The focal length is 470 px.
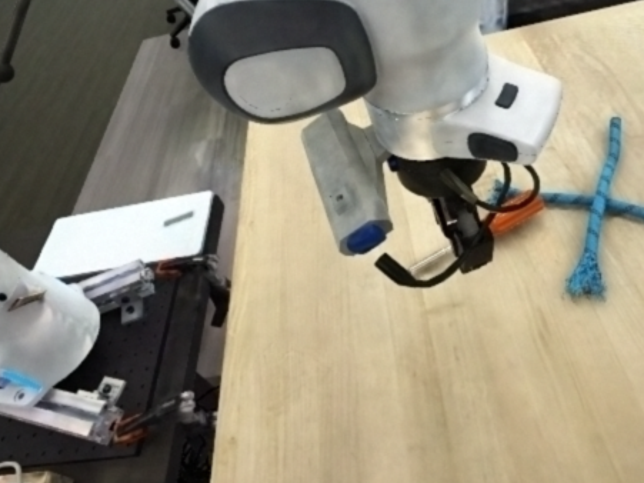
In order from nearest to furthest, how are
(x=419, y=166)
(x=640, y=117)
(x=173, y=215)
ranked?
(x=419, y=166) → (x=640, y=117) → (x=173, y=215)

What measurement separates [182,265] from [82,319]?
16.1cm

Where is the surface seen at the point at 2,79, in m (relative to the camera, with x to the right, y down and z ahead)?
(-0.590, -0.302, 0.879)

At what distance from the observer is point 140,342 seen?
74.8cm

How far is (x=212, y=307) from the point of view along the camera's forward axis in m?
1.67

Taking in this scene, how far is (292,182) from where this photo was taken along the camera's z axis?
69.7 centimetres

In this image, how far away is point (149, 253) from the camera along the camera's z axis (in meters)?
0.86

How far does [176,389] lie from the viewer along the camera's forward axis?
69.9 cm

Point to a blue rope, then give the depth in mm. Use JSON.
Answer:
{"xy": [587, 267], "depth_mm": 486}

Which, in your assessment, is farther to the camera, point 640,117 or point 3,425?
point 3,425

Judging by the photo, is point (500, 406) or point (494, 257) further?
point (494, 257)

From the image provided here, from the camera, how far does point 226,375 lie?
542mm

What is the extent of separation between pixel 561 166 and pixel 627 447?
0.34 m

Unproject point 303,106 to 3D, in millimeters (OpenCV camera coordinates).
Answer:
(-11, -81, 275)

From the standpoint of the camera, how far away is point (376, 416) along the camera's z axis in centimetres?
47.5

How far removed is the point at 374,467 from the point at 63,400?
45.2 centimetres

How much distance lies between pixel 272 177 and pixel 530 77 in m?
0.47

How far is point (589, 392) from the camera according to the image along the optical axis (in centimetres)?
43.7
